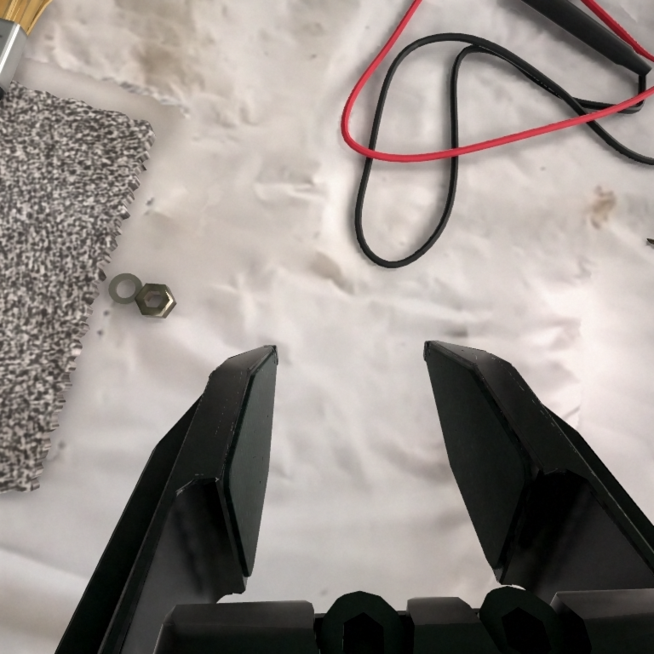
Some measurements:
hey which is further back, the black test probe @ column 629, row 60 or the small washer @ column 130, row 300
The black test probe lies farther out.
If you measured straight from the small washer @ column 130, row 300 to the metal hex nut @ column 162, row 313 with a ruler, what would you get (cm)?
roughly 1.6 centimetres
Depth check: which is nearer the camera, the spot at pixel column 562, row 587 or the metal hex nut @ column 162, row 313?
The spot at pixel column 562, row 587.
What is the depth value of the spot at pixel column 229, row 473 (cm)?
The depth is 5.5 centimetres.
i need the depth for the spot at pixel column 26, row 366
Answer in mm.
Depth: 149 millimetres.
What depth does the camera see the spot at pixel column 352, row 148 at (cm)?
Close to 17.4 centimetres.
